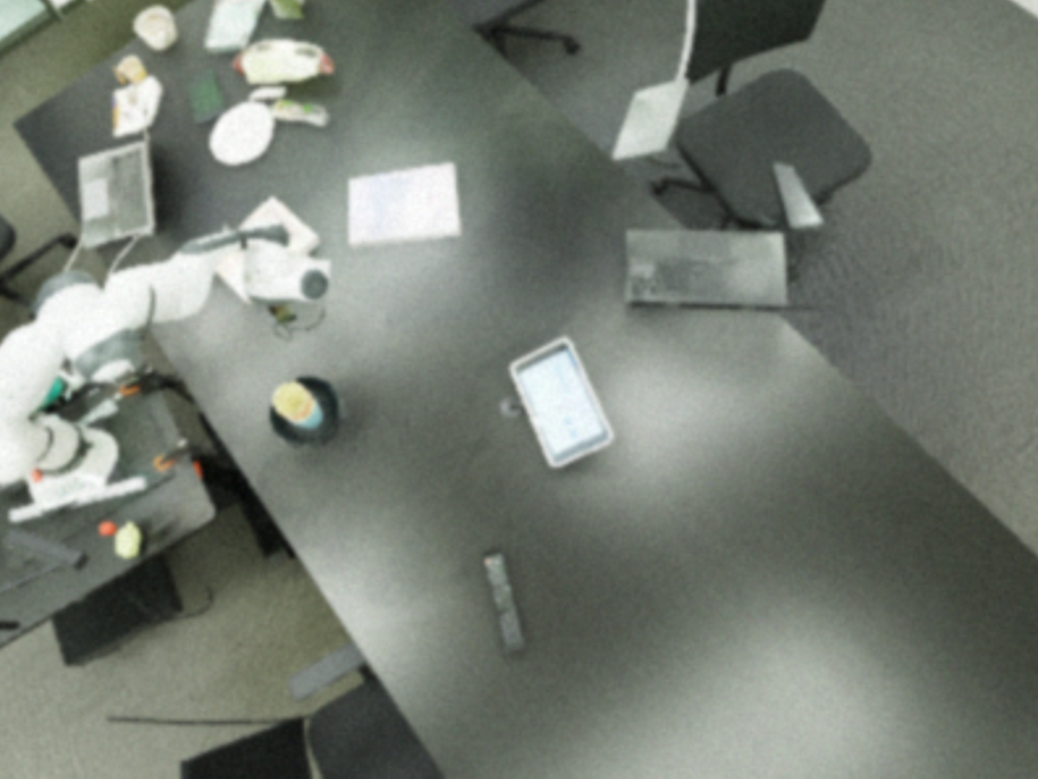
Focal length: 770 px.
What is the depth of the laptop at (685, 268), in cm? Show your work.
True span ~ 37.3 cm
Edge pixels: (626, 267), (785, 272)
Span in pixels = sqrt((785 - 626)**2 + (272 - 267)**2) = 159 px
Depth = focal length * true span / span in pixels = 770 * 37.3 / 159 = 180.6 cm
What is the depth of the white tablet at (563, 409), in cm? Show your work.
True span ~ 26.4 cm
Edge pixels: (537, 351), (584, 454)
Span in pixels = sqrt((584 - 537)**2 + (454 - 351)**2) = 113 px
Depth = focal length * true span / span in pixels = 770 * 26.4 / 113 = 179.9 cm
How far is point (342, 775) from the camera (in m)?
1.847
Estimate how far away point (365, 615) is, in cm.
170.1
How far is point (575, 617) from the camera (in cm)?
164.4
